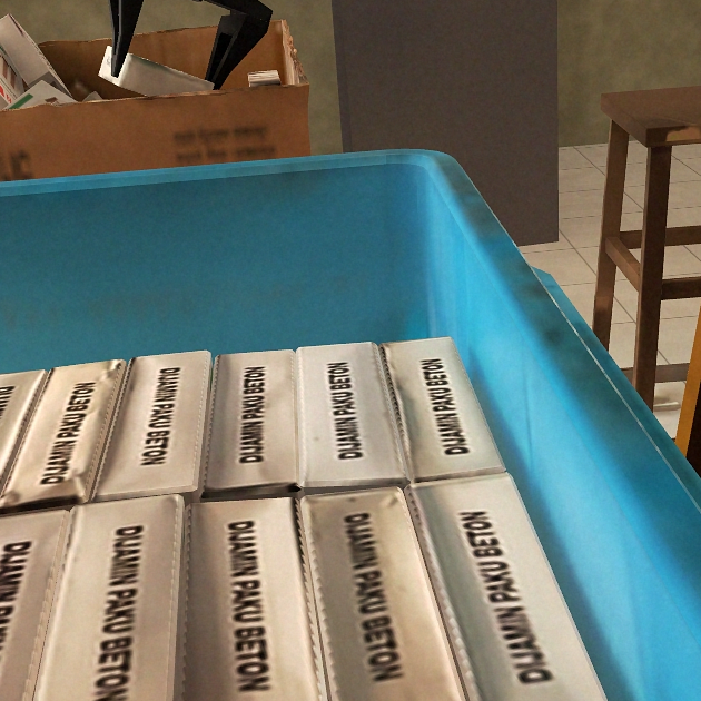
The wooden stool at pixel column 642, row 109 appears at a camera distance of 1.93 meters.
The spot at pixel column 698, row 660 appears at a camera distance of 0.18 meters.
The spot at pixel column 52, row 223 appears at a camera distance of 0.47 meters.
